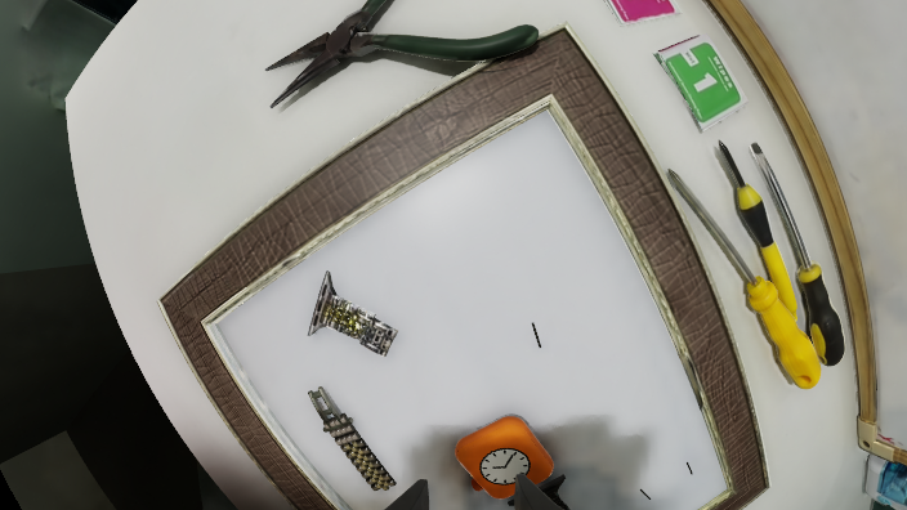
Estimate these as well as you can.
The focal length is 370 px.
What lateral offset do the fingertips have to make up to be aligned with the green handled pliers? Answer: 1.5 cm to the left
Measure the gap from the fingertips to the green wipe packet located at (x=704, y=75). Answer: about 21.2 cm
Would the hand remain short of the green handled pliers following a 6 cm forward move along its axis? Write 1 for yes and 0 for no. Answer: 0
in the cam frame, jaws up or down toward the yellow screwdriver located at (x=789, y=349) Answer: up
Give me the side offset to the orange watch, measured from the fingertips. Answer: 1.8 cm to the right
